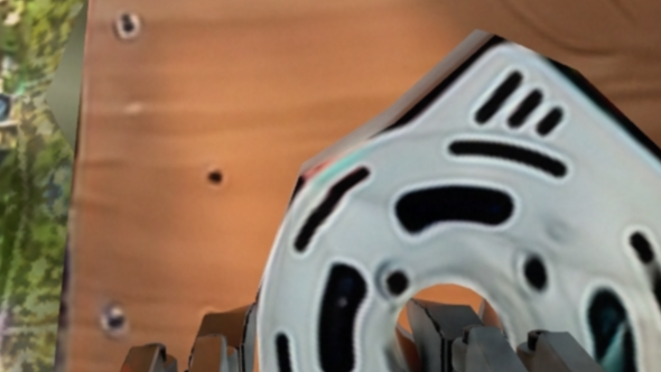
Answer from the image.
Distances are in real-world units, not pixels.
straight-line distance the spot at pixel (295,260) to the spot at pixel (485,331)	8.4 cm.
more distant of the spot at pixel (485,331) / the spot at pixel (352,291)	The spot at pixel (352,291).
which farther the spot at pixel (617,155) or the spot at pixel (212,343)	The spot at pixel (617,155).
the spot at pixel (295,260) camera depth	23.1 cm.
